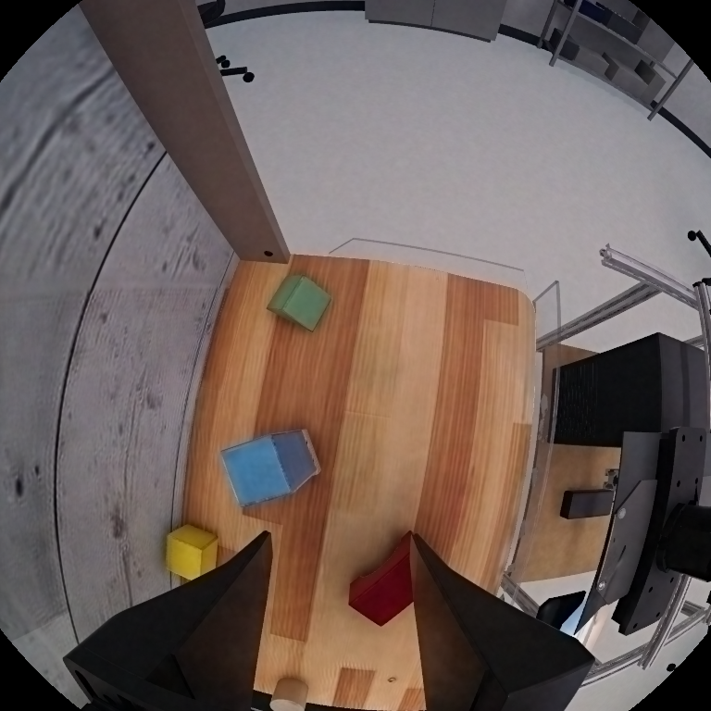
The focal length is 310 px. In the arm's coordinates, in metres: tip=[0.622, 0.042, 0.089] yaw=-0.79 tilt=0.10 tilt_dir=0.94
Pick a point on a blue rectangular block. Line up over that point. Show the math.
Blue rectangular block: at (283, 467)
Where the gripper would land: (349, 494)
Error right in the image ≈ -0.026 m
Error up in the image ≈ 0.030 m
Image right, in the arm's axes = (cos(yaw), sin(yaw)) = (cos(-0.79), sin(-0.79)) = (0.704, -0.710)
Image up, in the arm's axes = (-sin(yaw), cos(yaw)) = (0.710, 0.704)
Move = error right × image right + error up × image up = -0.026 × (0.704, -0.710) + 0.030 × (0.710, 0.704) = (0.003, 0.040) m
Target = tip + move = (0.622, 0.042) + (0.003, 0.040) = (0.625, 0.082) m
Distance to move = √(0.003² + 0.040²) = 0.040 m
Lined up before the move (within 0.02 m)? 0.040 ≥ 0.02, so no
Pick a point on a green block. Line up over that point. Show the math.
Green block: at (305, 312)
Where the gripper would land: (349, 494)
Error right in the image ≈ -0.030 m
Error up in the image ≈ 0.121 m
Image right, in the arm's axes = (cos(yaw), sin(yaw)) = (cos(-0.79), sin(-0.79)) = (0.704, -0.710)
Image up, in the arm's axes = (-sin(yaw), cos(yaw)) = (0.710, 0.704)
Move = error right × image right + error up × image up = -0.030 × (0.704, -0.710) + 0.121 × (0.710, 0.704) = (0.065, 0.106) m
Target = tip + move = (0.622, 0.042) + (0.065, 0.106) = (0.687, 0.148) m
Distance to move = √(0.065² + 0.106²) = 0.124 m
Lined up before the move (within 0.02 m)? 0.124 ≥ 0.02, so no
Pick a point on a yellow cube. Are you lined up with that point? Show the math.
Yellow cube: at (183, 544)
Where the gripper would land: (349, 494)
Error right in the image ≈ -0.108 m
Error up in the image ≈ -0.039 m
Image right, in the arm's axes = (cos(yaw), sin(yaw)) = (cos(-0.79), sin(-0.79)) = (0.704, -0.710)
Image up, in the arm's axes = (-sin(yaw), cos(yaw)) = (0.710, 0.704)
Move = error right × image right + error up × image up = -0.108 × (0.704, -0.710) + (-0.039) × (0.710, 0.704) = (-0.104, 0.049) m
Target = tip + move = (0.622, 0.042) + (-0.104, 0.049) = (0.518, 0.091) m
Distance to move = √((-0.104)² + 0.049²) = 0.115 m
Lined up (within 0.02 m)? 0.115 ≥ 0.02, so no
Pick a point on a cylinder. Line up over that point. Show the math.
Cylinder: at (296, 696)
Where the gripper would land: (349, 494)
Error right in the image ≈ -0.040 m
Error up in the image ≈ -0.184 m
Image right, in the arm's axes = (cos(yaw), sin(yaw)) = (cos(-0.79), sin(-0.79)) = (0.704, -0.710)
Image up, in the arm's axes = (-sin(yaw), cos(yaw)) = (0.710, 0.704)
Move = error right × image right + error up × image up = -0.040 × (0.704, -0.710) + (-0.184) × (0.710, 0.704) = (-0.159, -0.101) m
Target = tip + move = (0.622, 0.042) + (-0.159, -0.101) = (0.463, -0.059) m
Distance to move = √((-0.159)² + (-0.101)²) = 0.188 m
Lined up before the move (within 0.02 m)? 0.188 ≥ 0.02, so no
